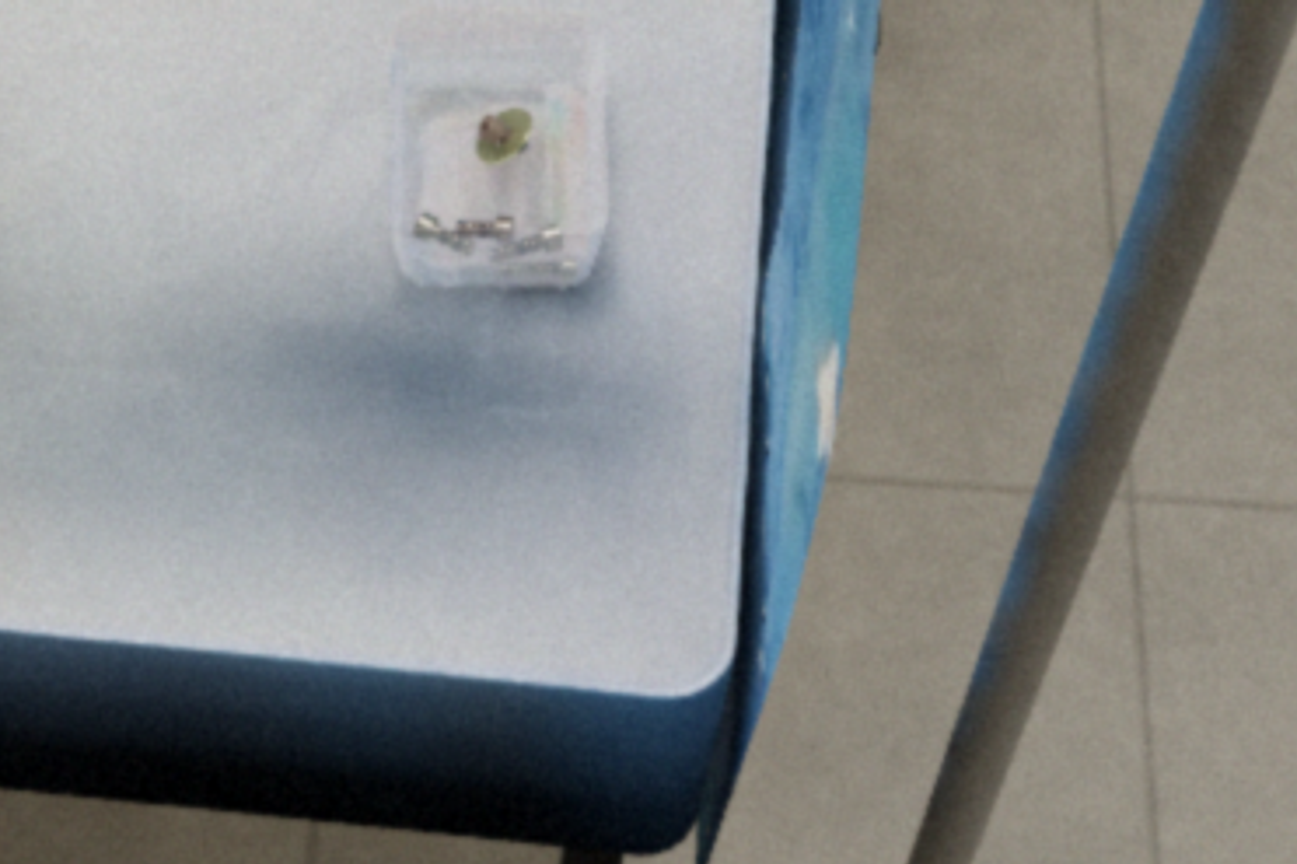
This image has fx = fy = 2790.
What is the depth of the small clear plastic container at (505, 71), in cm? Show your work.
Real size ≈ 10.5 cm
Opposite edges: (391, 146), (607, 146)
Size in pixels = 607 - 391 = 216 px
Distance from the camera = focal length * real size / size in pixels = 2790 * 10.5 / 216 = 135.6 cm
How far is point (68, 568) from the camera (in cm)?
123.1
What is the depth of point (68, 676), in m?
1.245
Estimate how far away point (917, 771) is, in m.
2.020
